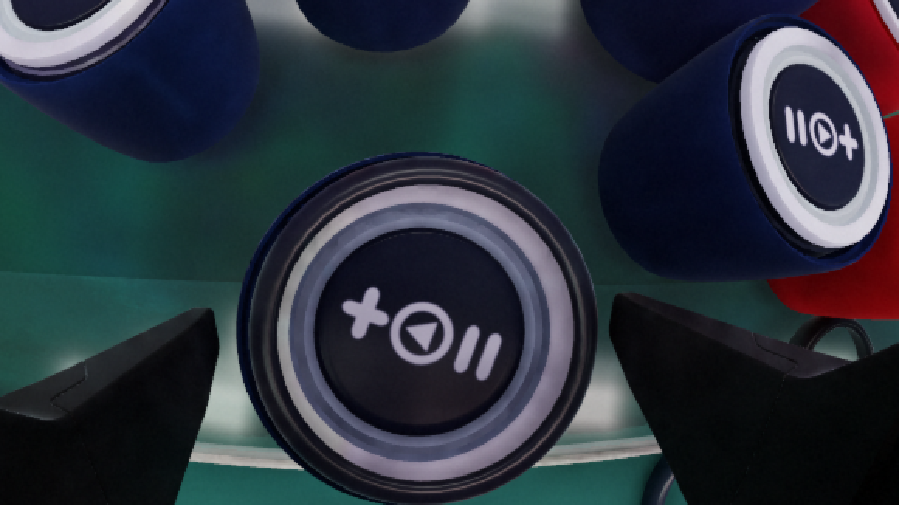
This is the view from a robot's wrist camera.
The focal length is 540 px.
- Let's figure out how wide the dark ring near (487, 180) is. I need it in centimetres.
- roughly 7.6 cm
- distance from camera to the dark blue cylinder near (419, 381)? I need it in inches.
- roughly 4.6 in
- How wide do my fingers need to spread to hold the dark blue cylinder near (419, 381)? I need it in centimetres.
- roughly 6.6 cm
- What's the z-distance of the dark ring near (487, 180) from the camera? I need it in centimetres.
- roughly 11.5 cm
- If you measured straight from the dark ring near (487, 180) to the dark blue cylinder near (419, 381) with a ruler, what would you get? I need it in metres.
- roughly 0.047 m
